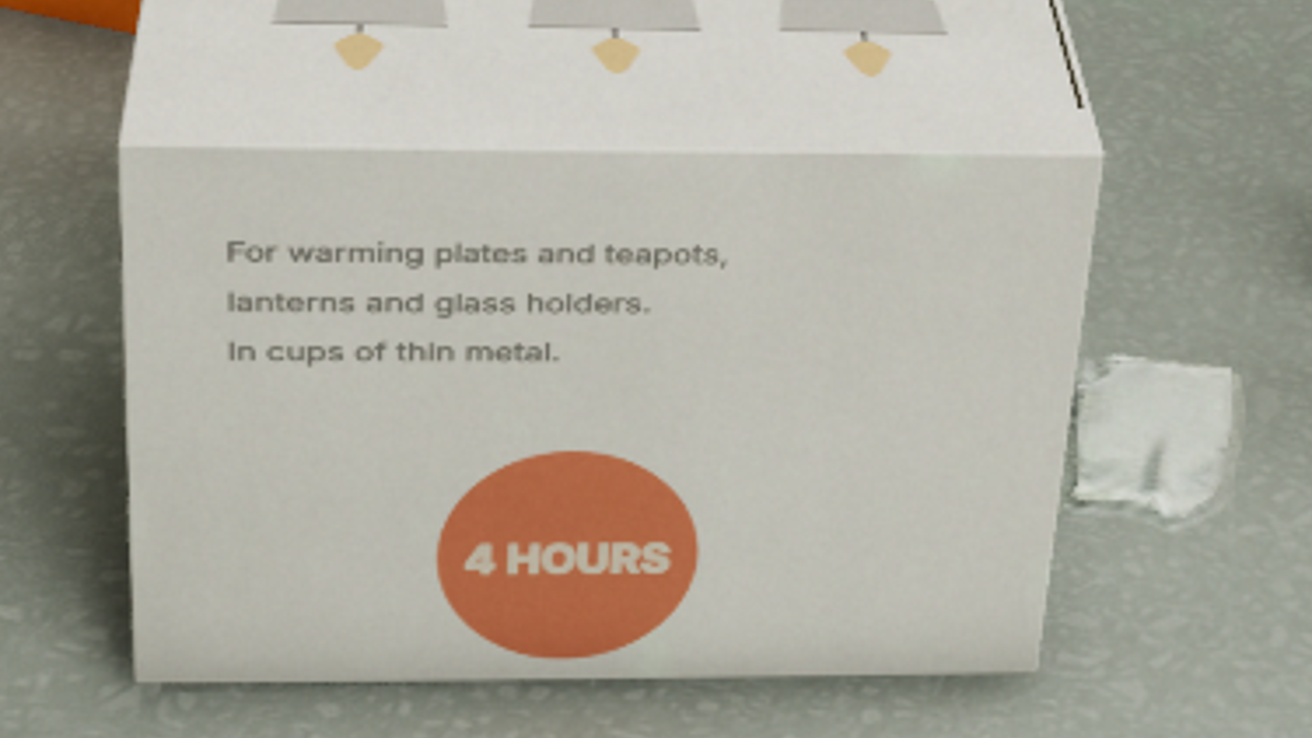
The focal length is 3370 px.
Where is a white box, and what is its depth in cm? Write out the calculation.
Location: (628, 351)
Endpoints: (122, 274), (1087, 265)
Size in the image = √((1087 - 122)² + (274 - 265)²) = 965 px
Physical size ≈ 13.0 cm
Depth = focal length × physical size / size in the image = 3370 × 13.0 / 965 = 45.4 cm
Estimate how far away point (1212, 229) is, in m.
0.615
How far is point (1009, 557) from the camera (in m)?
0.487
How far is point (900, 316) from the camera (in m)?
0.466
